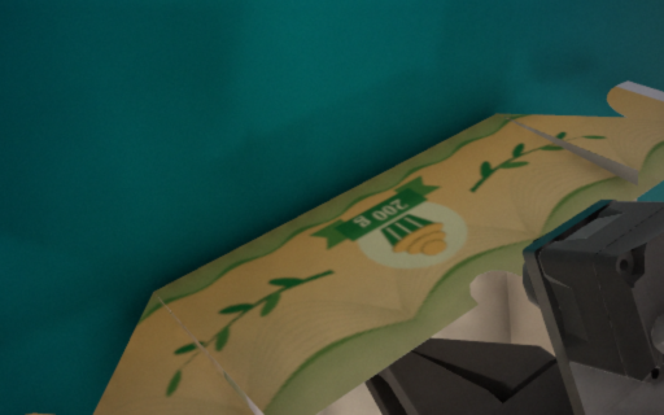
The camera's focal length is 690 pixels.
depth at pixel (523, 385): 186 mm
depth at pixel (157, 275): 199 mm
depth at pixel (560, 127): 244 mm
depth at pixel (143, 166): 186 mm
depth at pixel (302, 135): 212 mm
depth at pixel (627, 291): 114 mm
pixel (170, 253) camera range: 199 mm
dist pixel (170, 253) to pixel (523, 385): 105 mm
